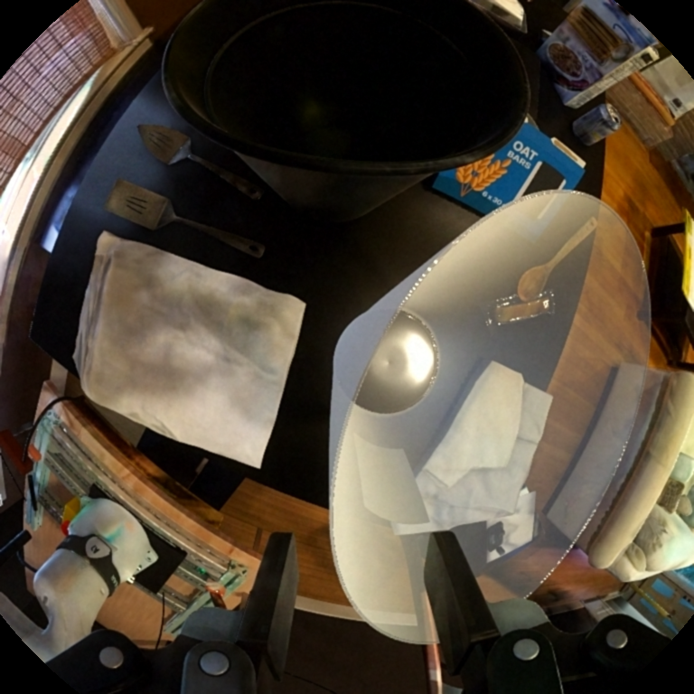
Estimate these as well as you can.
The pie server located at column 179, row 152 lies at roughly 36 centimetres from the camera.
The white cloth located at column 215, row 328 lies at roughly 37 centimetres from the camera.
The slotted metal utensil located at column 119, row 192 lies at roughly 32 centimetres from the camera.
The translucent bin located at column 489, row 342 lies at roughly 30 centimetres from the camera.
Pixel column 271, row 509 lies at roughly 123 centimetres from the camera.
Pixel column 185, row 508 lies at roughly 45 centimetres from the camera.
